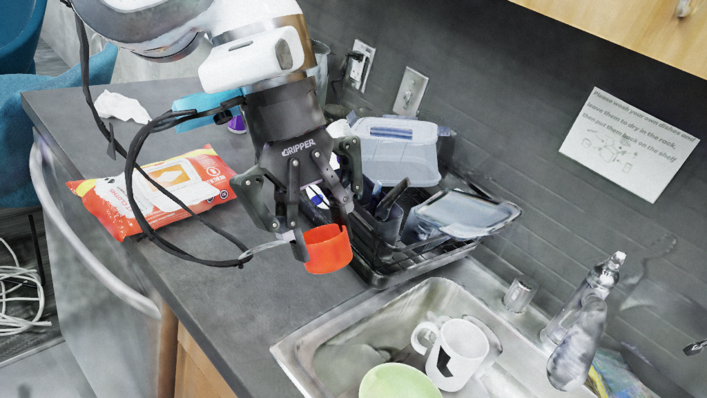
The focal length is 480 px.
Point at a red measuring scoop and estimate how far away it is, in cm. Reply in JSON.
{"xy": [320, 245], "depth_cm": 46.4}
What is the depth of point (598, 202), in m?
0.857
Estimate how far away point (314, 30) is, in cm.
123.9
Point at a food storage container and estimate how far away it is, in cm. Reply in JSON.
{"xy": [404, 132], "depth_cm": 86.8}
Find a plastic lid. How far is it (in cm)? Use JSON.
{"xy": [495, 216], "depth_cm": 88.8}
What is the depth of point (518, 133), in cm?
92.8
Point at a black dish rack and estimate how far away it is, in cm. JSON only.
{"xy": [389, 248], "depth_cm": 75.6}
